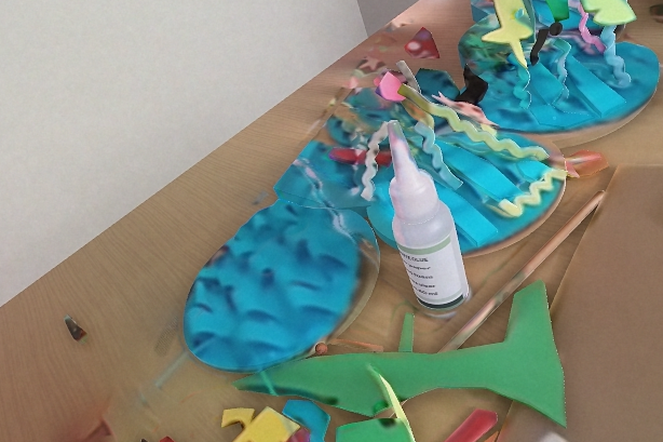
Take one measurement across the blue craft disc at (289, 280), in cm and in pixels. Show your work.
True size ≈ 16.2 cm
Endpoints: (206, 364), (357, 213)
Size in the image = sqrt((357 - 206)^2 + (364 - 213)^2) = 214 px
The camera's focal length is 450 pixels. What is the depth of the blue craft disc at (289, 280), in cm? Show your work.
Depth = focal length * true size / size in the image = 450 * 16.2 / 214 = 34.1 cm
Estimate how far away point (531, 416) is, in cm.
21.1
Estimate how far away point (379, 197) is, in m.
0.359
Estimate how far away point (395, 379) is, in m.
0.248
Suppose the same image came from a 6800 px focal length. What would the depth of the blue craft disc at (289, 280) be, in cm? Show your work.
Depth = focal length * true size / size in the image = 6800 * 16.2 / 214 = 514.8 cm
